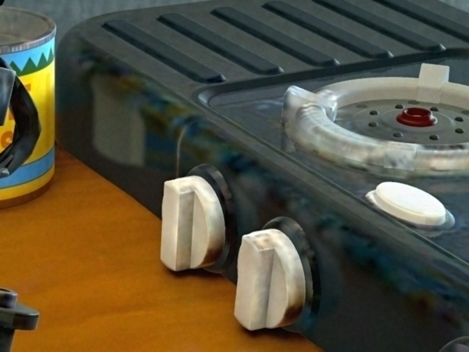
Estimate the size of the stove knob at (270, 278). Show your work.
Real span ≈ 3.0 cm
Edges: (268, 328), (274, 229)
Span in the image = √((274 − 268)² + (328 − 229)²) = 99 px
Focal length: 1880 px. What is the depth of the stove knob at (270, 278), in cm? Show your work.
Depth = focal length × real span ÷ span in the image = 1880 × 3.0 ÷ 99 = 57.0 cm
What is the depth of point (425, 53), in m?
0.705
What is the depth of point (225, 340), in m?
0.565
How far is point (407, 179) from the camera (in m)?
0.585
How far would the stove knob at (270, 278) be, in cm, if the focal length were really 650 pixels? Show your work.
Depth = focal length × real span ÷ span in the image = 650 × 3.0 ÷ 99 = 19.7 cm
